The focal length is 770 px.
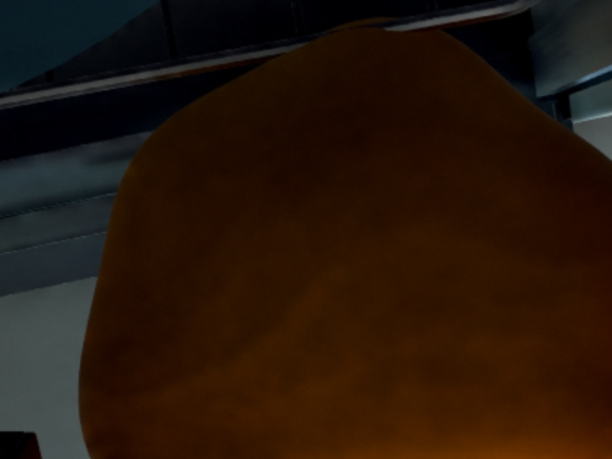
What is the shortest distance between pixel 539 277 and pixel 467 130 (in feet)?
0.069

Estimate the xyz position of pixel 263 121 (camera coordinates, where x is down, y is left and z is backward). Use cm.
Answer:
(-1.4, 0.5, -9.7)

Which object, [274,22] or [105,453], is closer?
[105,453]

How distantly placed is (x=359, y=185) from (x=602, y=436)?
44 mm

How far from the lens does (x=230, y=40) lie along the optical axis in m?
0.172

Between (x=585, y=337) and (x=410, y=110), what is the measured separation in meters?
0.035

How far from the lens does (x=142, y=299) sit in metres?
0.093

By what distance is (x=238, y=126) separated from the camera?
3.91 inches

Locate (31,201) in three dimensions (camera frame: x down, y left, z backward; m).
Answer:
(-0.006, 0.059, -0.167)

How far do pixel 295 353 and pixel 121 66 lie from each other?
0.109m

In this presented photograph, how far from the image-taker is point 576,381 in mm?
92

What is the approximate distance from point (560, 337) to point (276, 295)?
35 mm

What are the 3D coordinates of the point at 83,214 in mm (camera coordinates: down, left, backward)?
(-3, 47, -165)

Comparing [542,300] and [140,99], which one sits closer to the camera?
[542,300]

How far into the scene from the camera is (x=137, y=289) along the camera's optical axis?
9.5 centimetres

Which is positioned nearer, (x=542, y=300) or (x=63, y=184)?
(x=542, y=300)

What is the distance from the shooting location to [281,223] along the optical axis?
0.089 meters

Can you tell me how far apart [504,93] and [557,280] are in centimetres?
3.2

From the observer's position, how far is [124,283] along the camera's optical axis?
98 mm

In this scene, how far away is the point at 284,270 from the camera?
8.7 cm

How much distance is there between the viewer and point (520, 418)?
0.295ft
